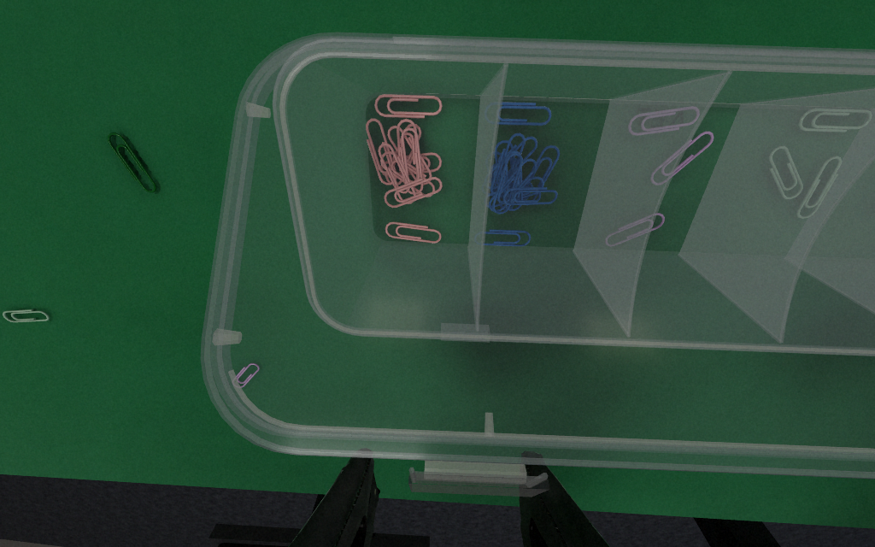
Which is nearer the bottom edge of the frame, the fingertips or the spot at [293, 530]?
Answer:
the spot at [293, 530]
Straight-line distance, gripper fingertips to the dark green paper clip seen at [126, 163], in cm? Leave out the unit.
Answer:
19.3
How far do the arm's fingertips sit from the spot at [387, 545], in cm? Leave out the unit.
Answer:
30.8
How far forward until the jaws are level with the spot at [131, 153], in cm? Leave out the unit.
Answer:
9.8
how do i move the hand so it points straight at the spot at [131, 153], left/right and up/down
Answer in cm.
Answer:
left 14.5 and up 7.6
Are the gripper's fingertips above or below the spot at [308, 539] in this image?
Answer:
above
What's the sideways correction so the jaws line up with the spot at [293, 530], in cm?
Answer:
left 14.5
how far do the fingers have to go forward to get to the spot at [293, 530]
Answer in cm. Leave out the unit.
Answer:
13.0
